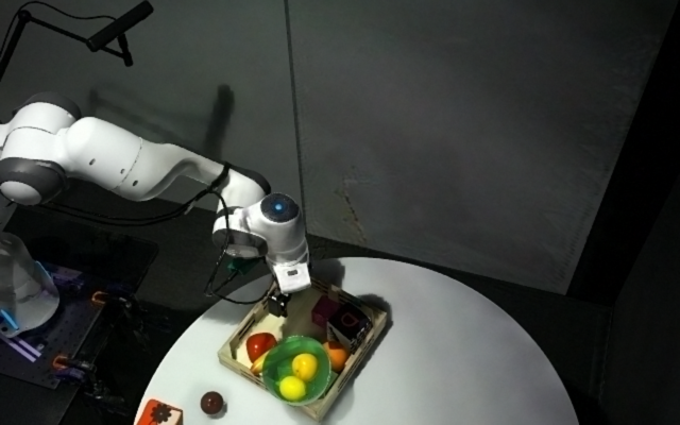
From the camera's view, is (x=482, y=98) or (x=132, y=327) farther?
(x=482, y=98)

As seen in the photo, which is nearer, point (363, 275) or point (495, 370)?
point (495, 370)

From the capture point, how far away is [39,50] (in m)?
2.593

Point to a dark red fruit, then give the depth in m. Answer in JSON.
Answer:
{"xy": [209, 406], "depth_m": 1.710}

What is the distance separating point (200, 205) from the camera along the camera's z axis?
3.032 meters

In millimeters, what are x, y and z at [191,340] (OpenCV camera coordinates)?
(-359, 310, 1867)

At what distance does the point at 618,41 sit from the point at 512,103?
347 millimetres

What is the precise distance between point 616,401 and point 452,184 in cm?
82.1

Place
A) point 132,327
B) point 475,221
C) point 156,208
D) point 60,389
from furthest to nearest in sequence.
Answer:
point 156,208
point 475,221
point 132,327
point 60,389

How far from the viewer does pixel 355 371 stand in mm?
1811

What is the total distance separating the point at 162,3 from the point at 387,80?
2.297ft

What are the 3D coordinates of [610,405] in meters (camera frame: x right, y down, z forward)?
(0.818, 0.583, 2.334)

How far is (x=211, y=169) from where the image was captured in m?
1.497

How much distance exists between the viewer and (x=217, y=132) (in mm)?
2653

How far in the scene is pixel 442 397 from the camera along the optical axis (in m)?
1.767

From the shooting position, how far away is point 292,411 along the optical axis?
1.751 m

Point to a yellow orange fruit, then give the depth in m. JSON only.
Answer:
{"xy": [305, 369], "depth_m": 1.686}

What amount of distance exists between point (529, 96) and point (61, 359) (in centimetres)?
138.8

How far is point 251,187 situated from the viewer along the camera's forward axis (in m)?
1.525
